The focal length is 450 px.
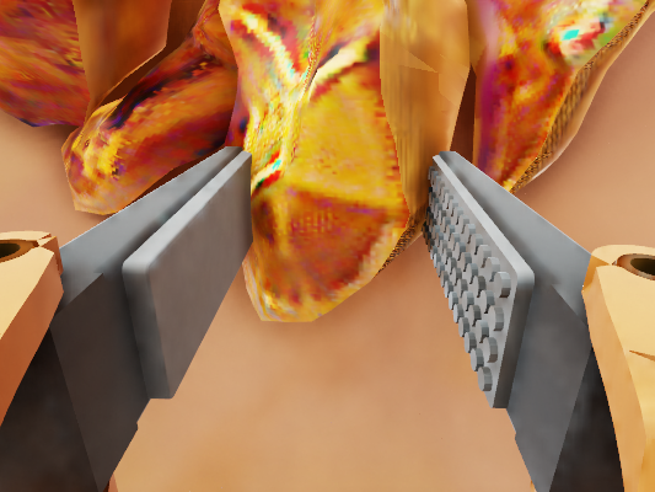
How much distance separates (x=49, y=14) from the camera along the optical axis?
0.315 ft

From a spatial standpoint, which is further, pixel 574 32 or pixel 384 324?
pixel 384 324

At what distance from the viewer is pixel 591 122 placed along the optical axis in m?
0.14

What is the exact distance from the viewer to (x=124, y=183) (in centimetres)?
12.4

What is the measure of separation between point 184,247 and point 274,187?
37 mm

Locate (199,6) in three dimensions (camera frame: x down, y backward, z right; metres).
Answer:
(-0.070, -0.133, -0.037)

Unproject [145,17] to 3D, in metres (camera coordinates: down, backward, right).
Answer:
(-0.058, -0.116, -0.046)

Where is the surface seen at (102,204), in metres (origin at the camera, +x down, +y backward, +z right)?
(-0.012, -0.128, -0.063)

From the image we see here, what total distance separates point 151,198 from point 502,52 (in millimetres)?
96

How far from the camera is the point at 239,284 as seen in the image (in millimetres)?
138

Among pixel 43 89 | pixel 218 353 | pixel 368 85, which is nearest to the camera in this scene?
pixel 368 85

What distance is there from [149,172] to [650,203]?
6.13 inches

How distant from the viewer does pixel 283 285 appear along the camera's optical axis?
0.341 ft

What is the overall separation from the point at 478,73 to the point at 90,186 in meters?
0.11

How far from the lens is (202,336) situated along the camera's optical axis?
2.82 inches

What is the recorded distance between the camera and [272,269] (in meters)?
0.10

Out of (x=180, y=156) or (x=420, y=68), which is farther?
(x=180, y=156)

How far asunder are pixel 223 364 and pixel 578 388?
11.6 cm

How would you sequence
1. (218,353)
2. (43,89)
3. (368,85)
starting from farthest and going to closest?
(218,353)
(43,89)
(368,85)

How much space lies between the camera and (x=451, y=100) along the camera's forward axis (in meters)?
0.12

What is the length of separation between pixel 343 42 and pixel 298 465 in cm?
12.4

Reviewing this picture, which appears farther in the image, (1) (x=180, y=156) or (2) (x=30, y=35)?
(1) (x=180, y=156)

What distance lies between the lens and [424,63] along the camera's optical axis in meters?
0.10
